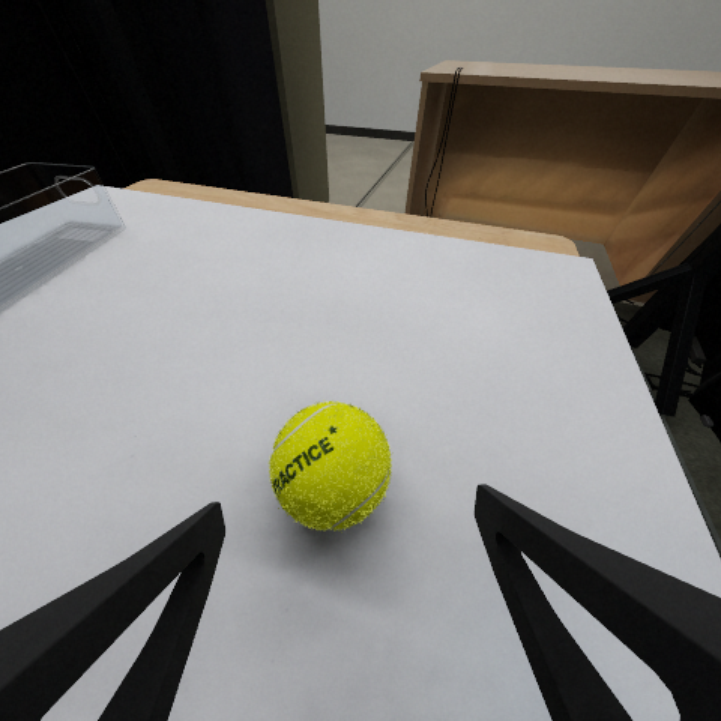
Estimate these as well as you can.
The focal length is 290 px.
Question: What's the actual width across the yellow tennis ball at [317, 475]?
(a) 0.6 inches (b) 0.3 inches (c) 2.4 inches (d) 1.2 inches
Answer: c

